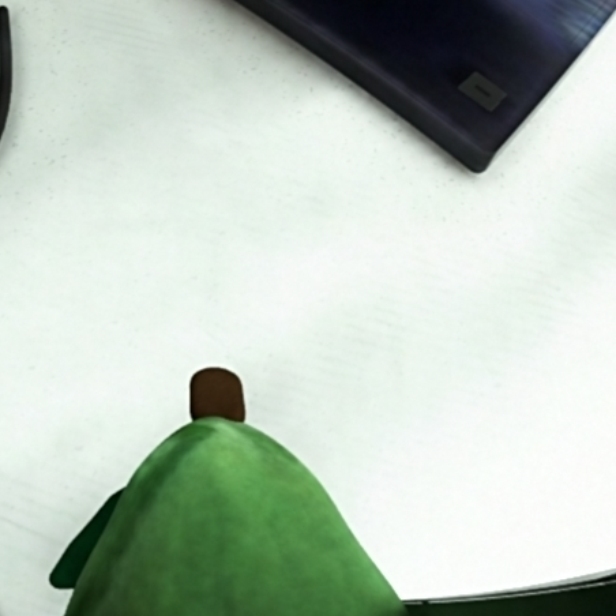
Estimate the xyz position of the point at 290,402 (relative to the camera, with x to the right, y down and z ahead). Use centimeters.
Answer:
(-0.5, 3.1, 20.9)

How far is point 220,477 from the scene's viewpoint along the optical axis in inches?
3.80

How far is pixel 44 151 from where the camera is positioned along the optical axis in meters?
0.233

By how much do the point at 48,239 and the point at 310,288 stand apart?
3.78 inches

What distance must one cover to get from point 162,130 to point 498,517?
19.4 centimetres

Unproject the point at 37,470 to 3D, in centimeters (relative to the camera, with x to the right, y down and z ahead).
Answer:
(-8.0, 5.3, 18.1)

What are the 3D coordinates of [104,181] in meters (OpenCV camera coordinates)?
(-0.077, -0.048, 0.232)

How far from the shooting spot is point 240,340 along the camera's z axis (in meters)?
0.215

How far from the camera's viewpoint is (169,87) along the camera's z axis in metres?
0.260

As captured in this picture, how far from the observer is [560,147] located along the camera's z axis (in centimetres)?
28.7

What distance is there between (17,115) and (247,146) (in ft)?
0.324

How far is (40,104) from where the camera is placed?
243mm

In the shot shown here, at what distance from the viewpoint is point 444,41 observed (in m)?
0.281

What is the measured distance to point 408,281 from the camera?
0.238 metres

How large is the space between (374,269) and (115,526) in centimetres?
15.9

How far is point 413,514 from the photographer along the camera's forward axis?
0.200m
